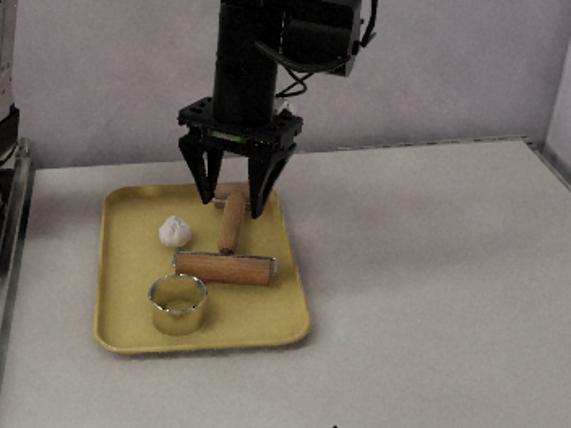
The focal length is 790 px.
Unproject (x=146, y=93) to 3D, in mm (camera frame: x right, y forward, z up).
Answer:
(-189, 1061, 165)

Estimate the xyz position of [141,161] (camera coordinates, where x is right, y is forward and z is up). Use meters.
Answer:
(-0.206, 1.119, 0.076)

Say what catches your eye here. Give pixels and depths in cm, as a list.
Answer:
- round ring cutter (197,295): 83.5 cm
- wooden double-ended rolling pin (234,208): 93.6 cm

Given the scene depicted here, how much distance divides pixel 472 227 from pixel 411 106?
0.235 metres

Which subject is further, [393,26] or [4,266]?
[393,26]

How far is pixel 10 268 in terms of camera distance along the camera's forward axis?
0.866 meters

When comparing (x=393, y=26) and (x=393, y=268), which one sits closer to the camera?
(x=393, y=268)

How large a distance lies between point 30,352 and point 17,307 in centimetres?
7.4

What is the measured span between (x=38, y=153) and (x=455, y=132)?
603mm

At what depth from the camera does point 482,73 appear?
113.9 centimetres

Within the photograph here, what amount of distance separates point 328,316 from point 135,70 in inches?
17.12

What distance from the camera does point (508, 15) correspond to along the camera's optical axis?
1097 mm

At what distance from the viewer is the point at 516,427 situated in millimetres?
732

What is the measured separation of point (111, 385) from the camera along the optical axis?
0.744m

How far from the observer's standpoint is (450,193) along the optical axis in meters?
1.056

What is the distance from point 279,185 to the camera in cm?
105.6

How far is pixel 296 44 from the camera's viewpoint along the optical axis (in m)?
0.667
